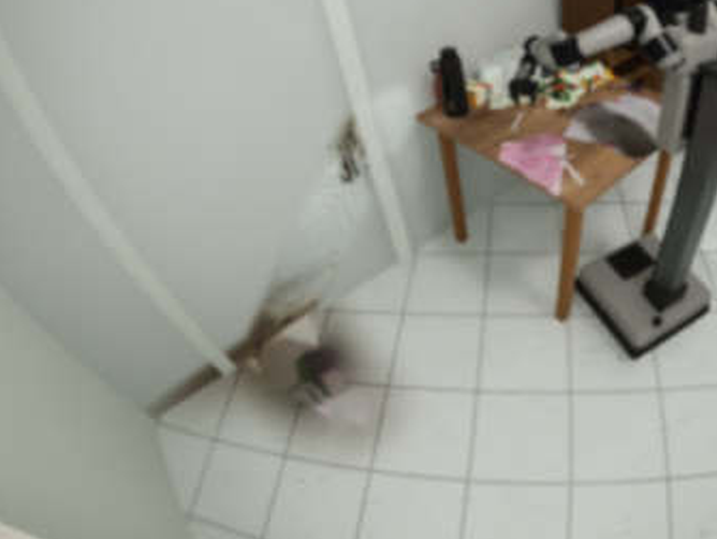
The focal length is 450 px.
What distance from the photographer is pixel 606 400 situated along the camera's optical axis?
1.56 metres

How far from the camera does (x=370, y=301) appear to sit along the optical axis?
225.8 centimetres

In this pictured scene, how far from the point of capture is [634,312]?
1.55m

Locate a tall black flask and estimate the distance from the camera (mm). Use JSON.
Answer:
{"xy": [454, 80], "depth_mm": 1623}

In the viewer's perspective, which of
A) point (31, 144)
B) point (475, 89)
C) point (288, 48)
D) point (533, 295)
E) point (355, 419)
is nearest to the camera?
point (31, 144)

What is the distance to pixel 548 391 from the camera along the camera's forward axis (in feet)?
5.48

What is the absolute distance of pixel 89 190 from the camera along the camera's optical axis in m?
1.36

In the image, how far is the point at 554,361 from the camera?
1747mm

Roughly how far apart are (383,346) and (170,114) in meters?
1.35

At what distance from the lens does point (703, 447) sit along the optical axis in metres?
1.27

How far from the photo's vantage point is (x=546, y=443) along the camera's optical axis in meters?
1.53

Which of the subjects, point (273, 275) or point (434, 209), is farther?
point (434, 209)

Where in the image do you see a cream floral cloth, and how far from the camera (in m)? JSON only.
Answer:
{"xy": [554, 93], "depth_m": 1.629}

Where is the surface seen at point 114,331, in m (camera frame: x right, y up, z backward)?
(-1.064, -0.275, -1.736)

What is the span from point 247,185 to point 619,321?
1588 millimetres

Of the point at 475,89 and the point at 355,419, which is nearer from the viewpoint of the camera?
the point at 475,89

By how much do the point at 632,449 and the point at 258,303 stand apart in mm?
1733

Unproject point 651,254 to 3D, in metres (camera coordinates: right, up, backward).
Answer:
(1.312, 0.056, -1.697)

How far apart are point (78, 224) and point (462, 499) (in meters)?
1.74
